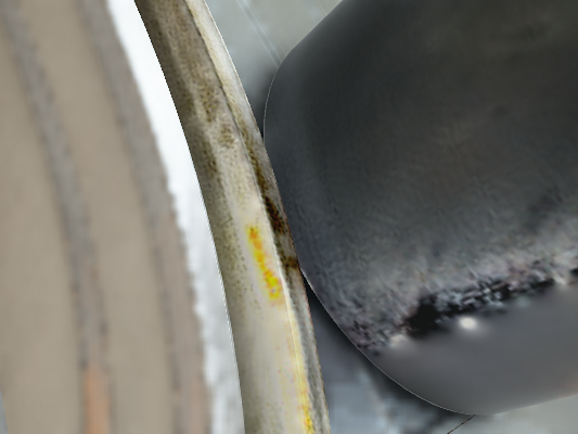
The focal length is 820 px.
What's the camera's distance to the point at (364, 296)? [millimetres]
248
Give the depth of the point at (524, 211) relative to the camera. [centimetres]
20.6
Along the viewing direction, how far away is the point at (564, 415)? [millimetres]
334
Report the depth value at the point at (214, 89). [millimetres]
223
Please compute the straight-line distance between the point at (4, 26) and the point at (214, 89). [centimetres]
5.5
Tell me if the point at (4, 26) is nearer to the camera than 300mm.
yes
